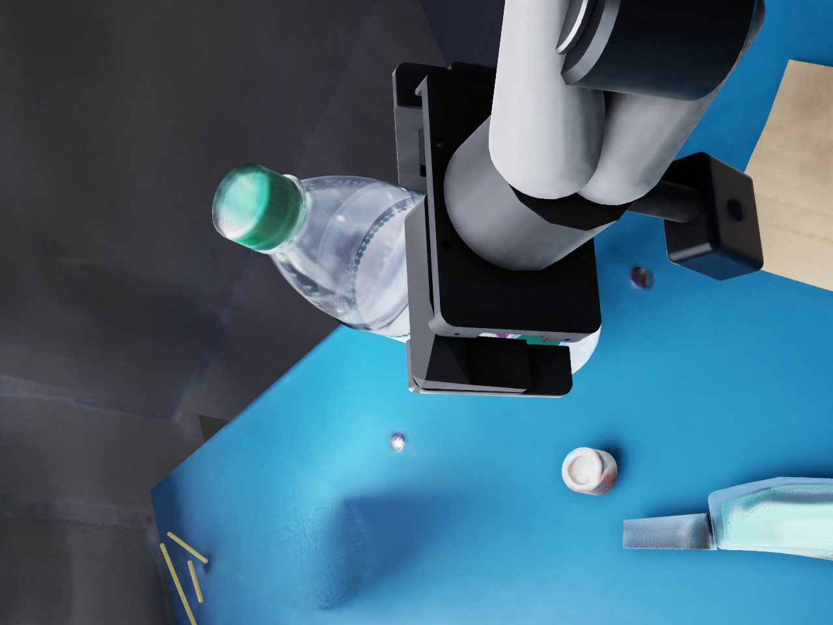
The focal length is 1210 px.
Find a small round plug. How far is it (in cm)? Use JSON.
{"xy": [602, 471], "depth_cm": 58.2}
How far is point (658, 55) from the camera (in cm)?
35.8
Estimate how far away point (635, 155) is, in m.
0.394
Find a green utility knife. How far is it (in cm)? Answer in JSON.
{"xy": [785, 526], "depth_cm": 51.1}
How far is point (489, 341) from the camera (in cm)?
46.1
